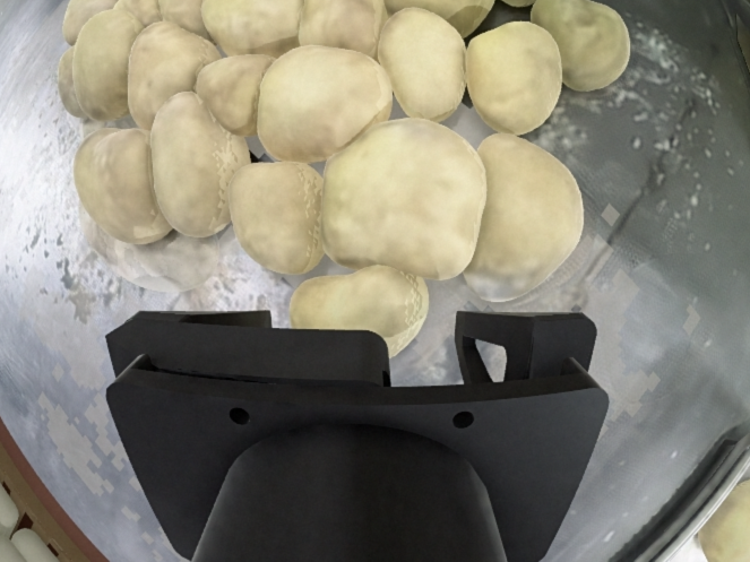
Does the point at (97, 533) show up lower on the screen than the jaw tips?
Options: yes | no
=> yes
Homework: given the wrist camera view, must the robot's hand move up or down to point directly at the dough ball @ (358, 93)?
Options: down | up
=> up
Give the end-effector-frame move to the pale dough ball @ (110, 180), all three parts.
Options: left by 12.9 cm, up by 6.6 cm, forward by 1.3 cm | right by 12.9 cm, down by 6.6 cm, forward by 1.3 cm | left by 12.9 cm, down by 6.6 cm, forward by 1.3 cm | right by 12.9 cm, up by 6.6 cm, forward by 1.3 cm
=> left by 12.9 cm, up by 6.6 cm, forward by 1.3 cm
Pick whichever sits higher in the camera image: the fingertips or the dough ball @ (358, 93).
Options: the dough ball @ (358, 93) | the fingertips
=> the dough ball @ (358, 93)
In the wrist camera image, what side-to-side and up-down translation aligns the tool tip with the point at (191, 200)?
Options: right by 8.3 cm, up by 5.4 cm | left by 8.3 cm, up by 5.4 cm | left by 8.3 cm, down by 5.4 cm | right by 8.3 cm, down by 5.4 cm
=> left by 8.3 cm, up by 5.4 cm
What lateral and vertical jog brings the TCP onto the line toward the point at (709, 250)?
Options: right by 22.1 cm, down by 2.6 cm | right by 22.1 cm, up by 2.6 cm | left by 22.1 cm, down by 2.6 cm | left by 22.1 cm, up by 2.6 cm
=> right by 22.1 cm, up by 2.6 cm
